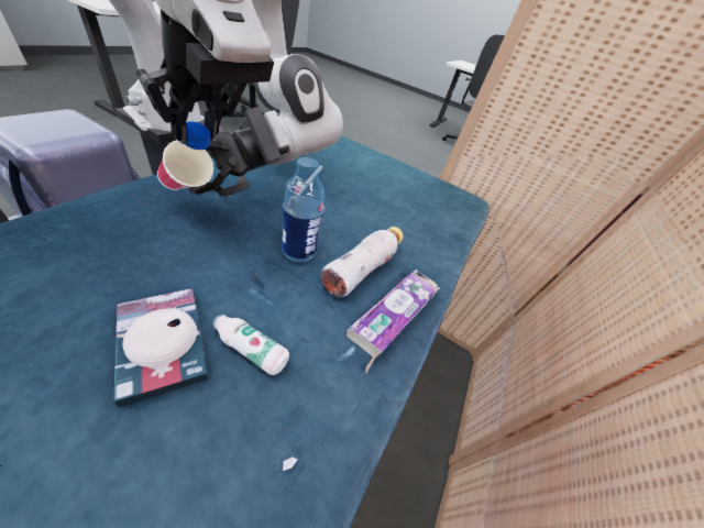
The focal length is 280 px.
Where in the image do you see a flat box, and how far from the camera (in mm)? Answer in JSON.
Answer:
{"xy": [177, 373], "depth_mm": 354}

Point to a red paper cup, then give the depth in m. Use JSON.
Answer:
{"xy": [196, 166], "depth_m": 0.552}

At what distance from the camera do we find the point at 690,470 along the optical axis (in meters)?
0.35

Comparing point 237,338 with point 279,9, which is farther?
point 279,9

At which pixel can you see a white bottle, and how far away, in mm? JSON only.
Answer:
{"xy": [369, 252], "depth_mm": 531}

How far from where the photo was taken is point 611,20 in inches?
24.61

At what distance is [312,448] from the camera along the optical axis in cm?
34.2

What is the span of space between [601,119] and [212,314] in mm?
999

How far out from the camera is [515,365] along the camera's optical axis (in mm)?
934

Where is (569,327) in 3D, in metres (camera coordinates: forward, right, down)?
(0.761, 0.587, 0.171)

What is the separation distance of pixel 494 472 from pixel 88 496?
2.765 ft

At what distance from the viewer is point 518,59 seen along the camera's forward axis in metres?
0.73

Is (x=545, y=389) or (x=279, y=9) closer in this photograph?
(x=279, y=9)

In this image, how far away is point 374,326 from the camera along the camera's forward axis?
17.61 inches

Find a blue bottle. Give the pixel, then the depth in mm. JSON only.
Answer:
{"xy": [297, 200], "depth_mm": 455}

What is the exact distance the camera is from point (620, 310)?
24.27 inches

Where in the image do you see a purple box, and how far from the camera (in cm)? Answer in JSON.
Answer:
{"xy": [417, 290], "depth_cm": 51.9}

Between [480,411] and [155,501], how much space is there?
3.326ft

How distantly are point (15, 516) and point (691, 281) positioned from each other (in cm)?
95.5

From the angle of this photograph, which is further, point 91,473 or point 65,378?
point 65,378

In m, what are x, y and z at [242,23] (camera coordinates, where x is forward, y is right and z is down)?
(0.289, -0.113, -0.247)

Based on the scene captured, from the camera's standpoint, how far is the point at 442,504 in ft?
2.92
